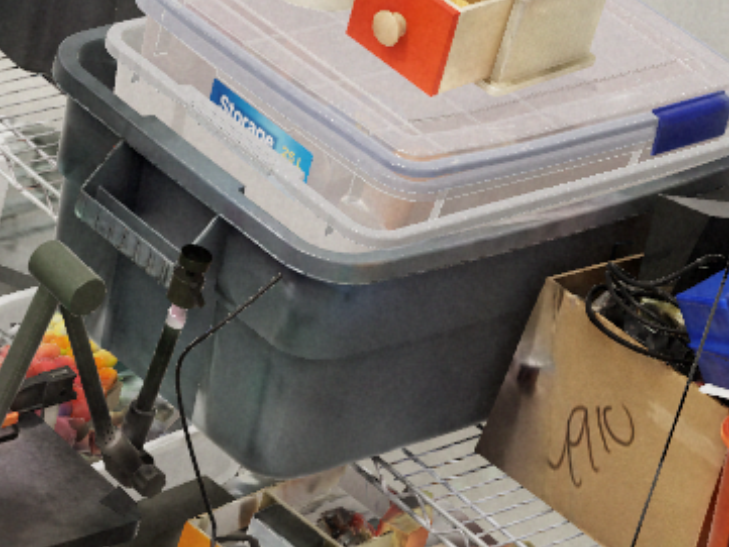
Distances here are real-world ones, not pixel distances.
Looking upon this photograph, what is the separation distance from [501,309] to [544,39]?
0.824 feet

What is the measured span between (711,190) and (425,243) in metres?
0.38

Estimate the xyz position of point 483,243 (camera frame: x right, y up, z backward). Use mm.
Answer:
(106, 27, -3486)

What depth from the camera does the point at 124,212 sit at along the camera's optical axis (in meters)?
3.51

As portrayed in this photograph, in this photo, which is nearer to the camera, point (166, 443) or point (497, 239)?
point (497, 239)

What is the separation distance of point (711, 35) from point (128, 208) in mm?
1324

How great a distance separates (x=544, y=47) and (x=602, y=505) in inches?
16.66

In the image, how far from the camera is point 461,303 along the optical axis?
355.1 centimetres

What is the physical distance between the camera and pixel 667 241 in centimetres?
357.9

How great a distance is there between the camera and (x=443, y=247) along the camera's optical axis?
3.45 m

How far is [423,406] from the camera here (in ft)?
11.89

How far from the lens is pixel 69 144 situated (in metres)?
3.61

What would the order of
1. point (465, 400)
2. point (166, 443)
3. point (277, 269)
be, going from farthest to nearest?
point (166, 443)
point (465, 400)
point (277, 269)

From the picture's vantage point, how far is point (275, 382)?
349.1 cm

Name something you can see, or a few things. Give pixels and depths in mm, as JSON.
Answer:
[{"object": "clear plastic container", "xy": [283, 71], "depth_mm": 3499}]

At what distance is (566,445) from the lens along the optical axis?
3.60 meters

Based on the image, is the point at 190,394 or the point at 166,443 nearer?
the point at 190,394

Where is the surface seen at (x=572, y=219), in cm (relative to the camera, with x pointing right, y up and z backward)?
(18.9, 5.0, -356.3)
